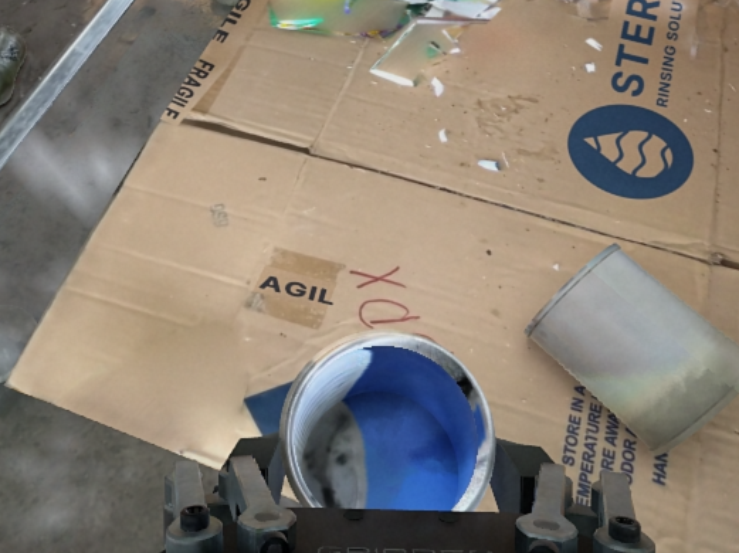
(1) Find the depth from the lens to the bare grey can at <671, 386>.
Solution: 32cm.
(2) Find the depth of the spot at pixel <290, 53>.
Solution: 50cm.
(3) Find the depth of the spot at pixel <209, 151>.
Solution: 45cm.
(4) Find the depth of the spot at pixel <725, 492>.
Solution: 35cm.
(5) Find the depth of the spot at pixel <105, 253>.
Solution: 41cm.
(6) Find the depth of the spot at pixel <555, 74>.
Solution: 50cm.
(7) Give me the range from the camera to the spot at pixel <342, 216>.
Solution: 43cm.
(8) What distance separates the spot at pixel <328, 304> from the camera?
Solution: 40cm.
